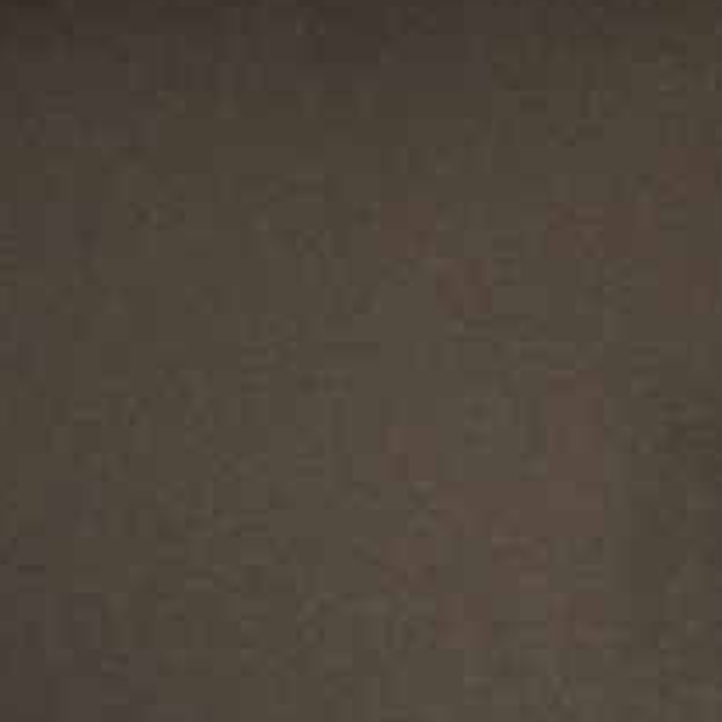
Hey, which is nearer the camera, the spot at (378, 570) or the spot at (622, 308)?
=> The spot at (378, 570)
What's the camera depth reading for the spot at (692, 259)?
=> ~373 cm
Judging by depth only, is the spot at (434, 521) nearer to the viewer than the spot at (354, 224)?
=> Yes
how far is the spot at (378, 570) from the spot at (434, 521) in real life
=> ~14 cm
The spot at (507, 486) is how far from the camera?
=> ~323 cm
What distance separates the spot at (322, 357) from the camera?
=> ~354 cm
